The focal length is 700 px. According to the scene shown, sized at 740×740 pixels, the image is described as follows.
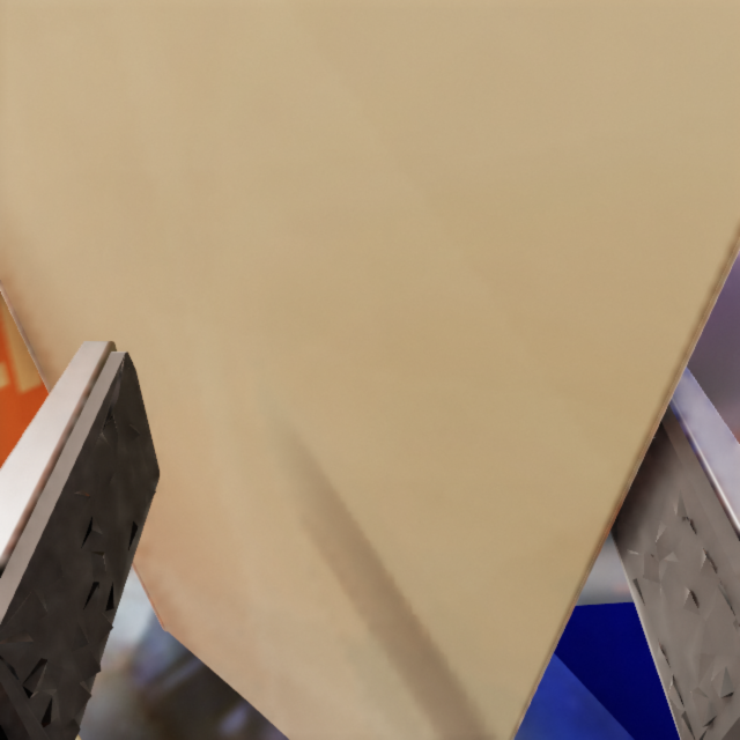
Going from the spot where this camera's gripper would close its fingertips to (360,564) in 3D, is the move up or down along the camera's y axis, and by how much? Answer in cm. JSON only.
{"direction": "down", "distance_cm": 3.4}

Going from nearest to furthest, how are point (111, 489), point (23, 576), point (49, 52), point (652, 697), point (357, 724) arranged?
point (23, 576) < point (111, 489) < point (49, 52) < point (357, 724) < point (652, 697)

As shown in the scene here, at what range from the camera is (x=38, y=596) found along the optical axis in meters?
0.067

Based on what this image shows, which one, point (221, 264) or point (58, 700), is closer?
point (58, 700)

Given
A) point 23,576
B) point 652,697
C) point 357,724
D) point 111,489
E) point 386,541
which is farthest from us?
point 652,697

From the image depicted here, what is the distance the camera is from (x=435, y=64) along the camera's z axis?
6.6 cm

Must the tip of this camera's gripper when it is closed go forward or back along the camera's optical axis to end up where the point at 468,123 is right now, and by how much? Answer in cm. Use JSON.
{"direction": "back", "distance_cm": 3.3}

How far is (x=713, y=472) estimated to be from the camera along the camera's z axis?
74 mm

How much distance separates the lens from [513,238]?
72mm

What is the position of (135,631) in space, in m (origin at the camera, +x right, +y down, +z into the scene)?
(-0.217, 0.243, 0.652)

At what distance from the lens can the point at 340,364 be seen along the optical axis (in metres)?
0.106

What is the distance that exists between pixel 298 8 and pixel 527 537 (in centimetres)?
7.4

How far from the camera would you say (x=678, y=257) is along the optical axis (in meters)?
0.061

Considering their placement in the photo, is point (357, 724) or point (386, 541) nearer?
point (386, 541)

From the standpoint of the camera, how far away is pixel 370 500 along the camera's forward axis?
0.413ft

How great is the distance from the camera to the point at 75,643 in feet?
0.248

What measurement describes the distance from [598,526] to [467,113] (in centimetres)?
5.3

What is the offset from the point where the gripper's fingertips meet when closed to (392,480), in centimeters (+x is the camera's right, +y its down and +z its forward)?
(0.3, 1.2, 1.6)

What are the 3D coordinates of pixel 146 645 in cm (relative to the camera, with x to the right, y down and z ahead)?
(-20.6, 25.4, 64.6)

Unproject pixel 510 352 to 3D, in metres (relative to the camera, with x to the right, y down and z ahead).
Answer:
(0.016, -0.002, 0.081)

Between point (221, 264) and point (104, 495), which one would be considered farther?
point (221, 264)

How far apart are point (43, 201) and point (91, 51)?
51 mm

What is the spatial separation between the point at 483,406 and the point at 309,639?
13.8cm

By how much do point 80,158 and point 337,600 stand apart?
111 millimetres

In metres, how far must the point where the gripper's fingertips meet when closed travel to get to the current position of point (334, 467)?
0.030

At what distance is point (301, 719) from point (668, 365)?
0.836 feet

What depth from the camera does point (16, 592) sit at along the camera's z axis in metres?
0.064
